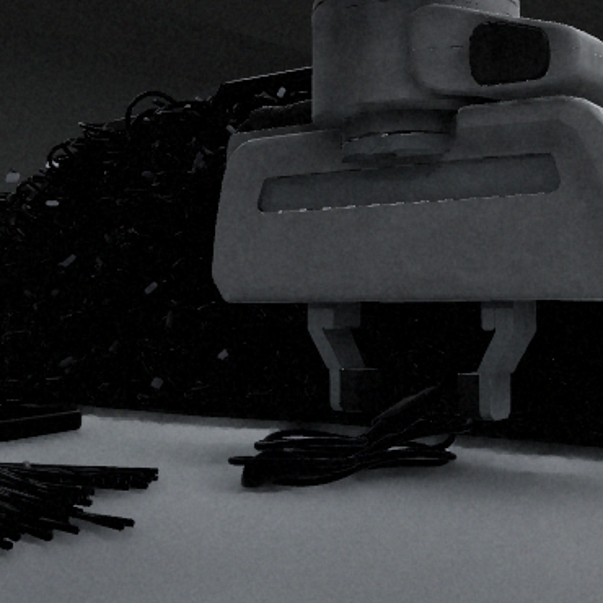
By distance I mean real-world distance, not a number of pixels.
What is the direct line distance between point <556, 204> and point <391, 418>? 4.0 in
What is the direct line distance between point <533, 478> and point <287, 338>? 8.7 in
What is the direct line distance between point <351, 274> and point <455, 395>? 3.9 in
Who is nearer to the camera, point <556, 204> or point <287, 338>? point <556, 204>
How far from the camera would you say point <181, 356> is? 22.7 in
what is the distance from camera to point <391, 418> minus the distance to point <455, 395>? -3.8 in
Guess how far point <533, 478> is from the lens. 14.4 in
